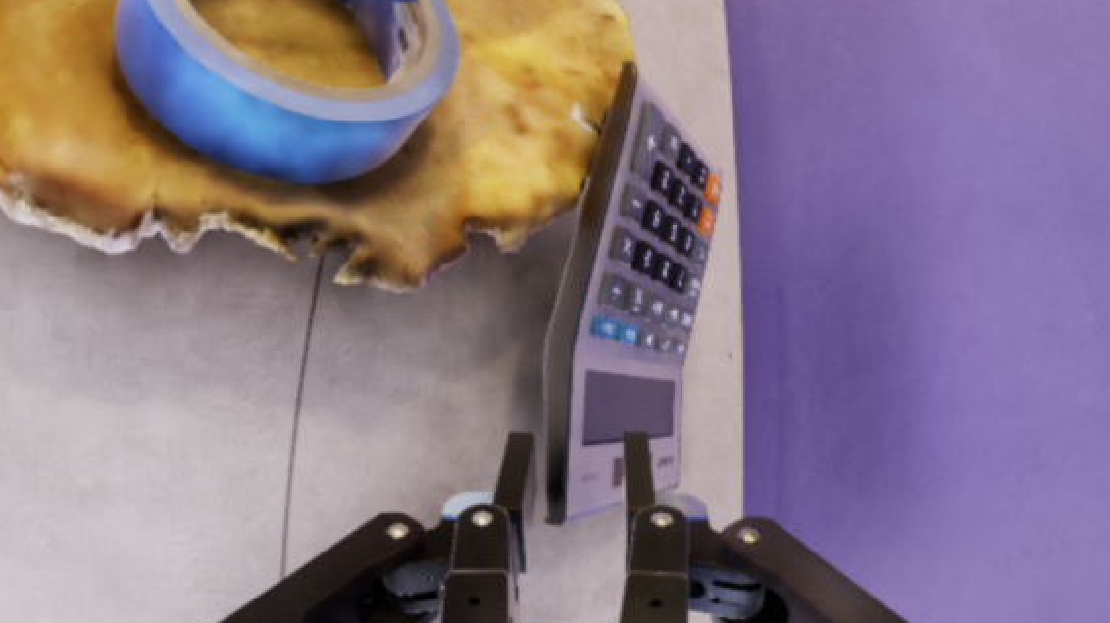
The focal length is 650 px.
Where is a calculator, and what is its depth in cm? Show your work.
Pixel: (640, 353)
Edges: (597, 513), (658, 92)
Span in the image = √((658 − 597)² + (513 − 92)²) = 425 px
Actual span ≈ 13.9 cm
Depth = focal length × actual span / span in the image = 650 × 13.9 / 425 = 21.3 cm
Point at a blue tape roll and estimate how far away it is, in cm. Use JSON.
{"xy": [324, 120], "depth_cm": 12.8}
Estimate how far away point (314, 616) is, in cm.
9.7
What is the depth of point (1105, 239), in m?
0.234
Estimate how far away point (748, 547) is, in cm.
11.8
